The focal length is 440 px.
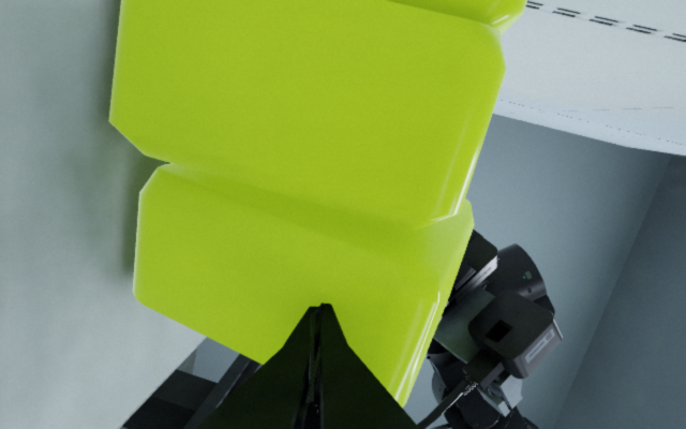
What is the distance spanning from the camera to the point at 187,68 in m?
0.14

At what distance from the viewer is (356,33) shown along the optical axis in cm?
12.5

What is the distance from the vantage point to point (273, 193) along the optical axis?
0.18 meters

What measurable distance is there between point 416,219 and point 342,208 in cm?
2.5

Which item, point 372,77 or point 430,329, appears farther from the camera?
point 430,329

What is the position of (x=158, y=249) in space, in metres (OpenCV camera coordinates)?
(-0.071, 0.013, 0.171)

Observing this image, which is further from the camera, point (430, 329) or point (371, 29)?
point (430, 329)

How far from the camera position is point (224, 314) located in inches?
6.52

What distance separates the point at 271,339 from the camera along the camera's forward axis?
6.29 inches

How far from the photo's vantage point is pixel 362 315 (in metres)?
0.14

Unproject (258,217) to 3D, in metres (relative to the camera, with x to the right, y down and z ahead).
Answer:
(-0.029, 0.001, 0.154)

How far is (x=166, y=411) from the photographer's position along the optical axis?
0.39 m

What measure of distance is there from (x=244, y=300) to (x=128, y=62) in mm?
88

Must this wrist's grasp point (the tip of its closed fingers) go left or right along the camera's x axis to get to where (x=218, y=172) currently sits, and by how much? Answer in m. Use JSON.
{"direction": "left", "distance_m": 0.036}

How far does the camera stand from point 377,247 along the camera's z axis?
14.9cm

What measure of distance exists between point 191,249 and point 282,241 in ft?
0.13

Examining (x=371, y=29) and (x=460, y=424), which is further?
(x=460, y=424)

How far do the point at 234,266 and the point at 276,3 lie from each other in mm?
87

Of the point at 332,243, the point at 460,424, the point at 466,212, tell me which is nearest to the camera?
the point at 332,243

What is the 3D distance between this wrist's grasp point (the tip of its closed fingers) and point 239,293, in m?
0.03

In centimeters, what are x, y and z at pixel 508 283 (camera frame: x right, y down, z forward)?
(14.2, 5.9, 38.1)

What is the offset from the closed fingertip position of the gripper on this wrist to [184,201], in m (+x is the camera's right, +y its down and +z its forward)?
(-0.052, -0.042, 0.013)

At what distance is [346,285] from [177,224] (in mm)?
69

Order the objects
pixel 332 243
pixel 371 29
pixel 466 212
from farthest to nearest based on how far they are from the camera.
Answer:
pixel 466 212 > pixel 332 243 > pixel 371 29

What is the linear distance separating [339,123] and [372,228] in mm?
48

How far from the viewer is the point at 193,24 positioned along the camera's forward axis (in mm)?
132

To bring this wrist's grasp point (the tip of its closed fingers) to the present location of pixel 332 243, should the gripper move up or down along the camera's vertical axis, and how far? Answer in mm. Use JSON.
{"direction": "up", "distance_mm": 28}
